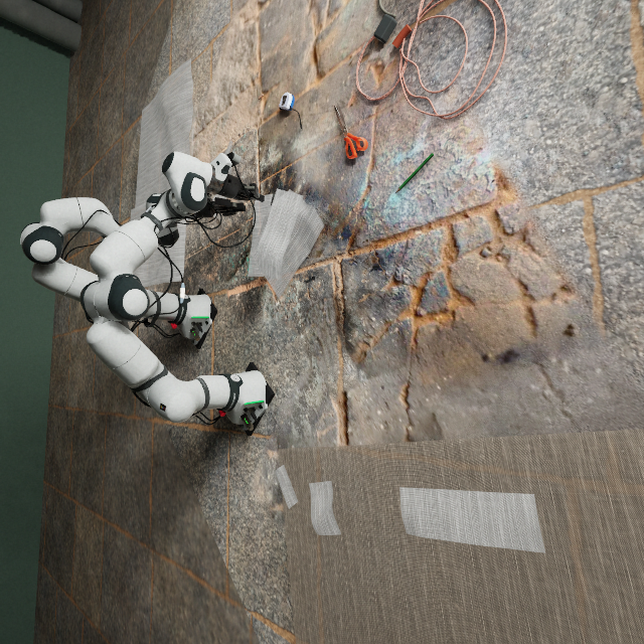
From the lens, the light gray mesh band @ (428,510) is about 1.01 meters away.
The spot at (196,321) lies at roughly 1.76 meters from the camera.
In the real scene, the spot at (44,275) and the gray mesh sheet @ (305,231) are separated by 0.86 meters, point to point.
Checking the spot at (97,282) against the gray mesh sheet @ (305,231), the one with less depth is the spot at (97,282).
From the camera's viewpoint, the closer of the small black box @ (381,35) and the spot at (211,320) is the small black box @ (381,35).
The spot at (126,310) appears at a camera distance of 1.07 meters.
